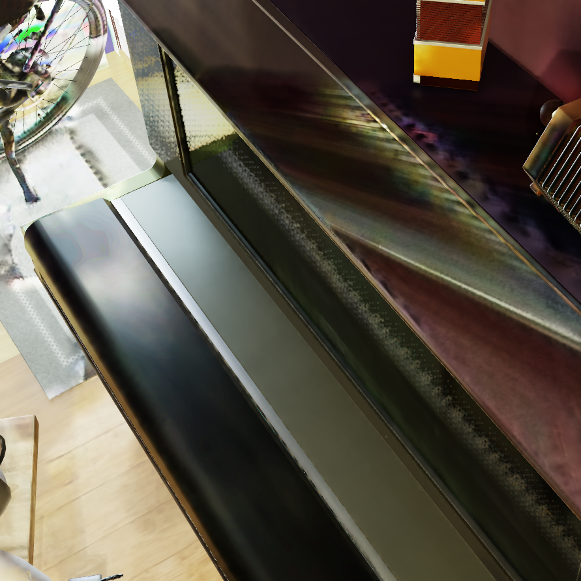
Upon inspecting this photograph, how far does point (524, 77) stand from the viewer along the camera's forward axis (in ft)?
5.526

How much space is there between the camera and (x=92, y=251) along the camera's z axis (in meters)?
2.173

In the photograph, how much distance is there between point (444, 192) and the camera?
5.031 feet

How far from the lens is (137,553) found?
267.7 cm

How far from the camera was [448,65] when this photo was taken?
1.645m

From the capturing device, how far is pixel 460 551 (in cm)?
172.7

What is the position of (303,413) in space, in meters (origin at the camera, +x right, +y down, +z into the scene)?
(0.022, 0.210, 1.920)

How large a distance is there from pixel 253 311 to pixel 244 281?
0.078 meters

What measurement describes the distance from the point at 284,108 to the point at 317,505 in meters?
0.623

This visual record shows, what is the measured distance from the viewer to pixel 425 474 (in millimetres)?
1718

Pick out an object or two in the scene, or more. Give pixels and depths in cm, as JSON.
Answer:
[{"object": "long black panel", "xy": [148, 362], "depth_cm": 197.8}]

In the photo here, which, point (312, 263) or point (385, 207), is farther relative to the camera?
point (312, 263)

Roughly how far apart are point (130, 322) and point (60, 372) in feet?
3.518

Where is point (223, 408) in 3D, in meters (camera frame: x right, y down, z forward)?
(-0.115, 0.201, 1.909)

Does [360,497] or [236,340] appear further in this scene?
[236,340]

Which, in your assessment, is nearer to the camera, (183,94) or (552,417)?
(552,417)

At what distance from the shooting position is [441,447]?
1.635m

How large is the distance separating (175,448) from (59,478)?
108.0cm
